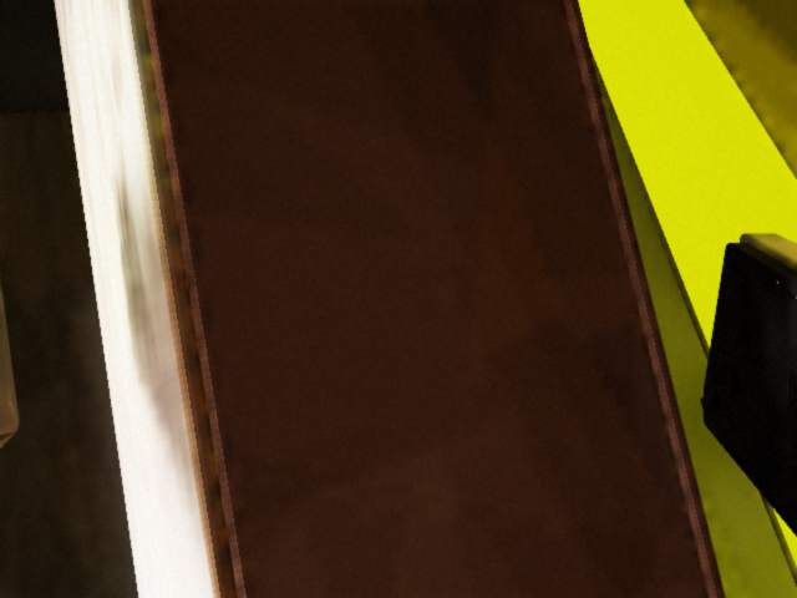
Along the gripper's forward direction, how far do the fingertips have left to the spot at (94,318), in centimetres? around 23 centimetres
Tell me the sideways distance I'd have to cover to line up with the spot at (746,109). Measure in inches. right by 2 inches
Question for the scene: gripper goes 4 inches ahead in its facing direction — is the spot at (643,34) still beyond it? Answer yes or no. no
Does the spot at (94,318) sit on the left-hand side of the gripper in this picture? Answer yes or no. yes
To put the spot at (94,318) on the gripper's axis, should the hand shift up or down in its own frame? down
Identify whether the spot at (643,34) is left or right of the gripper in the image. right
